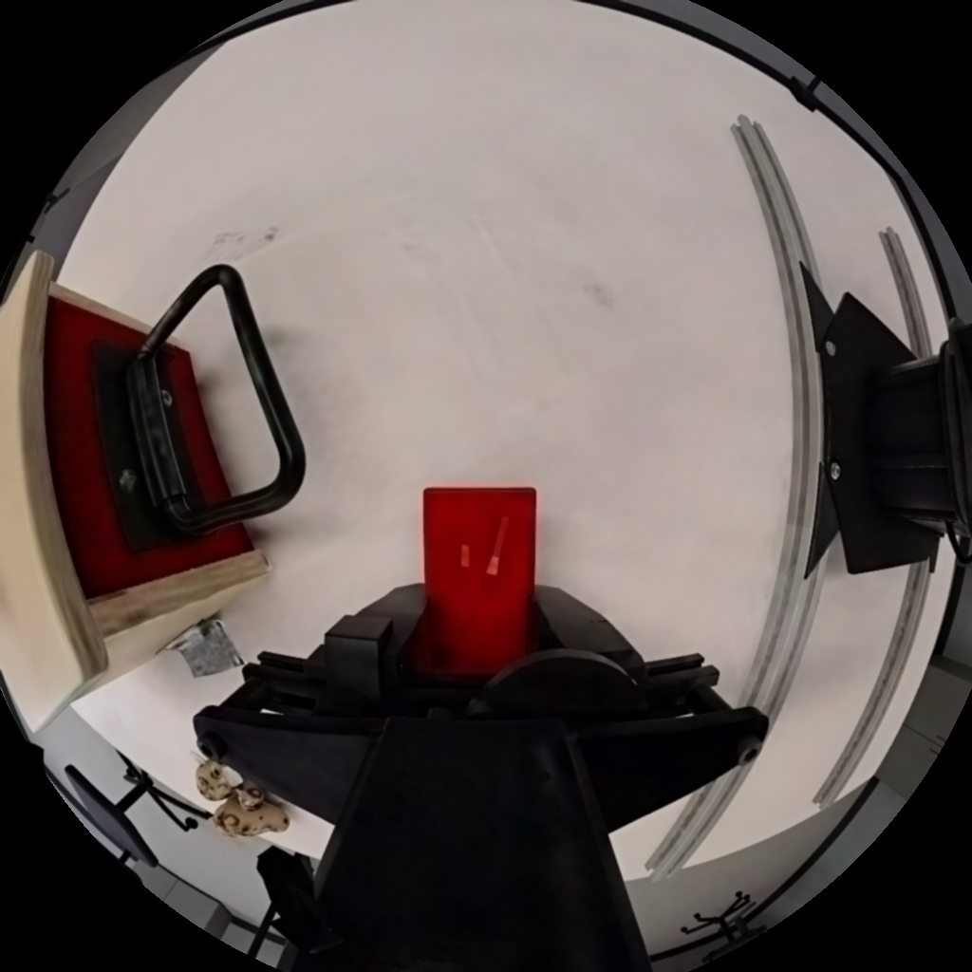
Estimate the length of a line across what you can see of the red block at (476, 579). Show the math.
Actual span ~ 2.9 cm
Edges: (424, 579), (534, 579)
Span in the image = 534 - 424 = 110 px
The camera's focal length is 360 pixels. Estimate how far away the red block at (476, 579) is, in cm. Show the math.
Depth = focal length * actual span / span in the image = 360 * 2.9 / 110 = 9.5 cm
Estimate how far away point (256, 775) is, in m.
0.039
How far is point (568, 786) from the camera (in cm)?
2.9
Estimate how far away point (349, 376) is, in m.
0.138
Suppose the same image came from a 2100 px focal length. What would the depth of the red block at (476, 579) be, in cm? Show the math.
Depth = focal length * actual span / span in the image = 2100 * 2.9 / 110 = 55.4 cm
